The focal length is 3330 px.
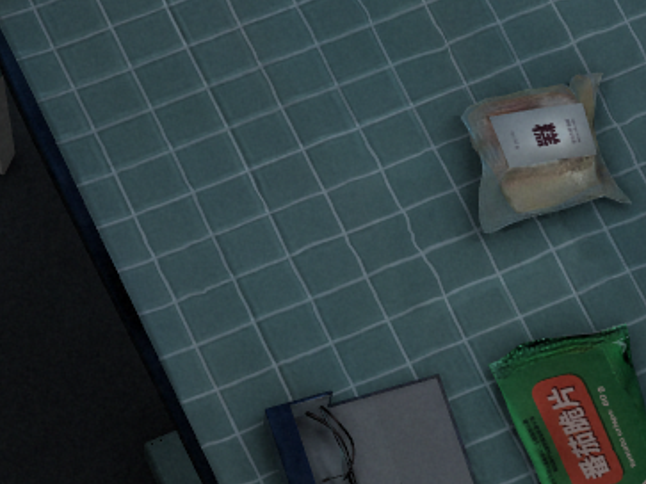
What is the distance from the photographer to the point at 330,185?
2.55 m

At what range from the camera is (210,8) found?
8.539 feet

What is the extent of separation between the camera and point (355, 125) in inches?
101.21

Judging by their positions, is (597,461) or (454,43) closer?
(597,461)

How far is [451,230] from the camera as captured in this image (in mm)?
2541

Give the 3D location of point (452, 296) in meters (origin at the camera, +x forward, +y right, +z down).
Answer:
(2.521, 0.098, 0.041)

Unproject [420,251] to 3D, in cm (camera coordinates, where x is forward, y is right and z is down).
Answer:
(253.3, 7.4, 0.7)

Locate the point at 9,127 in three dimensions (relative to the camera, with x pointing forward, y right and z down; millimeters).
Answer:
(3298, -310, -114)

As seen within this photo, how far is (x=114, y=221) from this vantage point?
2.53 metres

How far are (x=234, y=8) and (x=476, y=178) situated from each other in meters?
0.23

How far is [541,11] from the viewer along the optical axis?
2617 mm

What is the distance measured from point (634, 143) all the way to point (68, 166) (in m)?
0.44

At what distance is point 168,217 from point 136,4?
18.3 cm

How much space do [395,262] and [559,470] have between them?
211mm

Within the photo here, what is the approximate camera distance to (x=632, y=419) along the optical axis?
2463 mm

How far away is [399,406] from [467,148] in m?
0.22

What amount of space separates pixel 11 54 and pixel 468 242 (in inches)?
15.13

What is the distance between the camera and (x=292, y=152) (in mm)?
2559

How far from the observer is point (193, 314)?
2.50 m
